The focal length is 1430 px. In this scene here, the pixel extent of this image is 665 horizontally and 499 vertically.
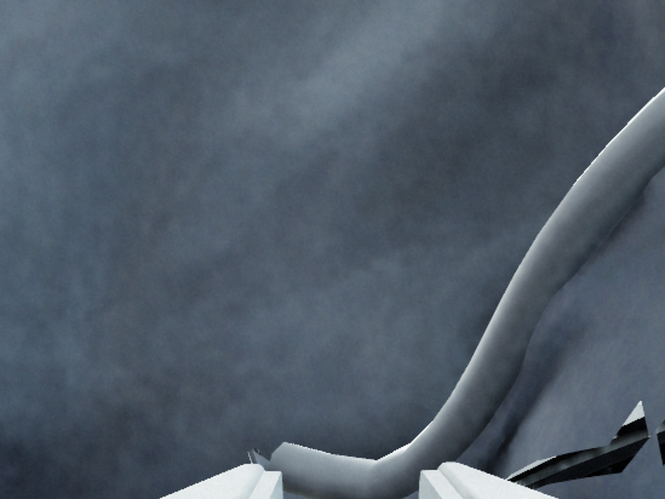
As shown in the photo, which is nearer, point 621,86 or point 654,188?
point 654,188

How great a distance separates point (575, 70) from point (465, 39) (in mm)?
13

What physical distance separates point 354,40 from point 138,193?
0.094 feet

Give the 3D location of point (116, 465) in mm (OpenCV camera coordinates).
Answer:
(-21, 21, 139)

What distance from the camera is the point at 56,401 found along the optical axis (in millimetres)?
138

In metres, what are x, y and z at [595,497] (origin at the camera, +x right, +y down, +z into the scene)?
(0.018, 0.017, 0.096)

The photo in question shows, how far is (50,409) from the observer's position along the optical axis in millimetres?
137

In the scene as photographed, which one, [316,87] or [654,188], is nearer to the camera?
[654,188]

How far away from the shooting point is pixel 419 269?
147 mm

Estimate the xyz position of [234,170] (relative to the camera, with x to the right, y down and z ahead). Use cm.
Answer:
(-1.0, -0.8, 14.7)

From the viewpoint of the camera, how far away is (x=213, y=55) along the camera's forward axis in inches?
5.94

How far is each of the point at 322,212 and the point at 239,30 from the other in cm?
2.2

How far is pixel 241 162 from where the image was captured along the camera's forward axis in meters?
0.15

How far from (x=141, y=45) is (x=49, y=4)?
0.40 inches

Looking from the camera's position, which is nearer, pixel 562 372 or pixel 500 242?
pixel 562 372

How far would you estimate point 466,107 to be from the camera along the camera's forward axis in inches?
5.95

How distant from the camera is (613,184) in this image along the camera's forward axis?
8.7cm

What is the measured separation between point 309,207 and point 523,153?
0.02 meters

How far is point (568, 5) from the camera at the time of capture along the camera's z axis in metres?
0.15

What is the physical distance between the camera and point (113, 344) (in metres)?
0.14

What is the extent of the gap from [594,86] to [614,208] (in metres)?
0.07
